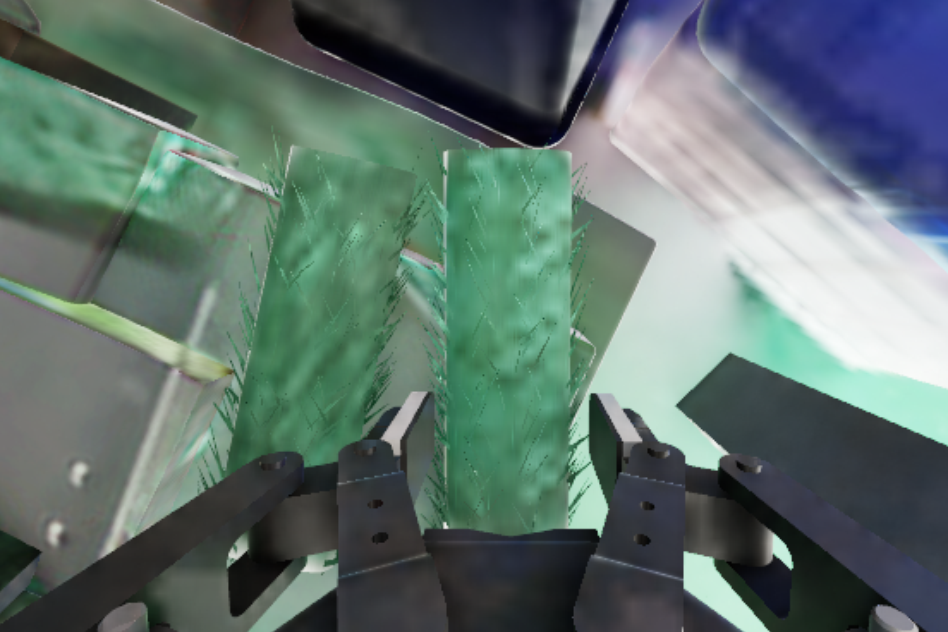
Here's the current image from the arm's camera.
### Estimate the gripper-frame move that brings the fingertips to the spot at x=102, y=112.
Left: 5.1 in / up: 4.0 in / forward: 0.3 in.

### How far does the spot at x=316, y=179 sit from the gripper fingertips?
4.1 in.

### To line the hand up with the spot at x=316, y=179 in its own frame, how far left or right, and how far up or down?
Left: 2.5 in / up: 3.1 in.

